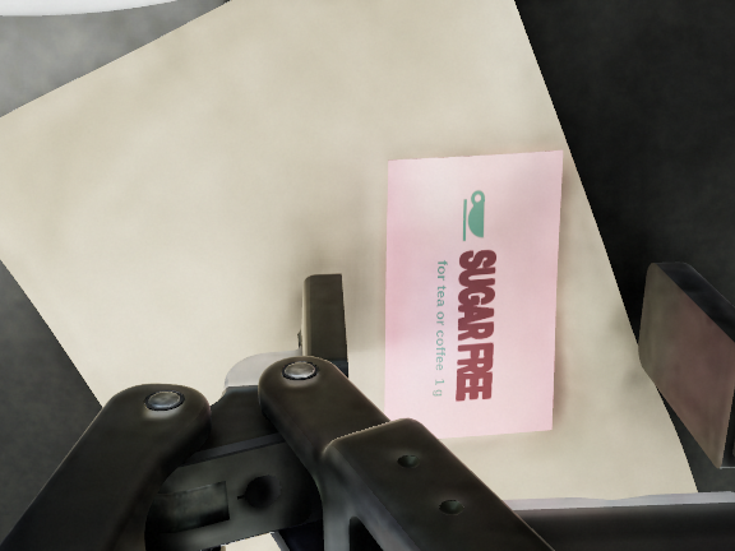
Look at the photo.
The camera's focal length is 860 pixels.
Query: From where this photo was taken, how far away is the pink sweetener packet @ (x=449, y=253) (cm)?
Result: Somewhere near 16.4 cm.
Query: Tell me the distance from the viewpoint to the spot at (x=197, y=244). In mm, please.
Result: I'd estimate 165 mm.
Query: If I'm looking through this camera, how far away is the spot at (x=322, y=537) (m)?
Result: I'd say 0.121 m.
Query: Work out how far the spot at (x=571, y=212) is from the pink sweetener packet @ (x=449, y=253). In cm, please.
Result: They're about 2.4 cm apart.
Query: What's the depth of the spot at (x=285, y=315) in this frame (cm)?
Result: I'd estimate 17.1 cm.
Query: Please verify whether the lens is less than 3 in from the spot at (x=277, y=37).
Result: no
